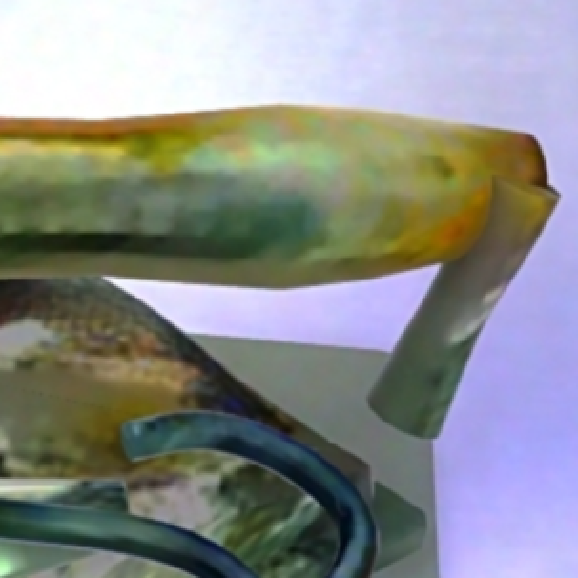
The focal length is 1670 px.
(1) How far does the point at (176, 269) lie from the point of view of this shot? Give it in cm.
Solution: 29.8 cm
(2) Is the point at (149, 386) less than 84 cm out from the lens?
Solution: yep
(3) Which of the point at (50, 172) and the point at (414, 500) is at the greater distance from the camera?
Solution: the point at (414, 500)
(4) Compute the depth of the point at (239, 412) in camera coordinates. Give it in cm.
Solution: 34.3 cm
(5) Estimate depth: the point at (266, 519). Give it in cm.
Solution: 33.5 cm
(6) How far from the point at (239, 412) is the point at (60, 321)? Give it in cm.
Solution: 4.2 cm
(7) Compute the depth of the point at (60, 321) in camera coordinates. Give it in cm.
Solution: 34.6 cm
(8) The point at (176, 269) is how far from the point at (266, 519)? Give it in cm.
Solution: 6.4 cm
